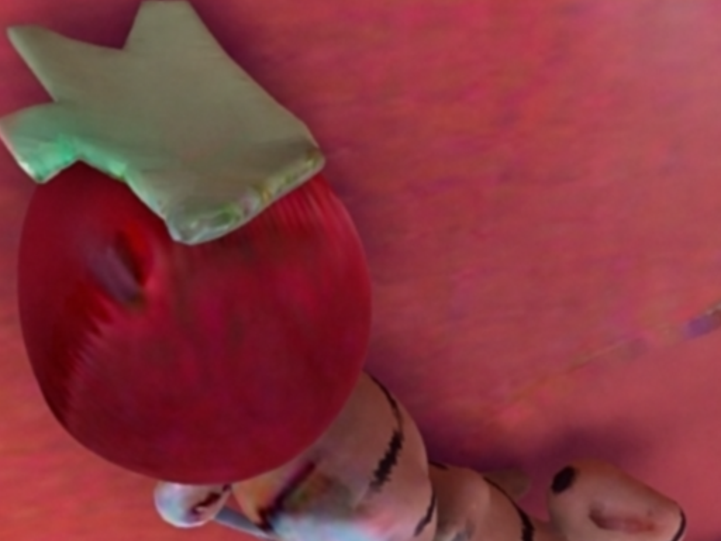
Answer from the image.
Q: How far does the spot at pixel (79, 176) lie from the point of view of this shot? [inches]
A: About 5.4 inches
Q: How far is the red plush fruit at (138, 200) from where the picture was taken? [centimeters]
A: About 13.3 centimeters
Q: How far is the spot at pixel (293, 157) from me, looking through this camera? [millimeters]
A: About 129 millimeters
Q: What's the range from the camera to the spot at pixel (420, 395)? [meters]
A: About 0.203 meters
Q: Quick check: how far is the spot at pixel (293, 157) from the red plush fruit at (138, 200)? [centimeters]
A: About 1.8 centimeters
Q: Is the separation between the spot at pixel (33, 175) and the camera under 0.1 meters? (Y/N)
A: N
